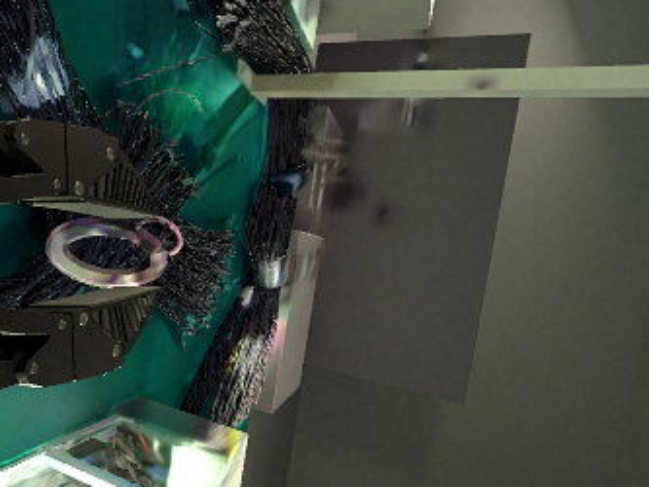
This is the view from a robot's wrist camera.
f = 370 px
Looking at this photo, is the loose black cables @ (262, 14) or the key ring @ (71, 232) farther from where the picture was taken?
The loose black cables is deeper.
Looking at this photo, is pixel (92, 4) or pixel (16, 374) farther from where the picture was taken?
Pixel (92, 4) is deeper.
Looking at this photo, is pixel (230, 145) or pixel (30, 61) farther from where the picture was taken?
Pixel (230, 145) is deeper.
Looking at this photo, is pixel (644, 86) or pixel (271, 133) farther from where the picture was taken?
Pixel (271, 133) is deeper.
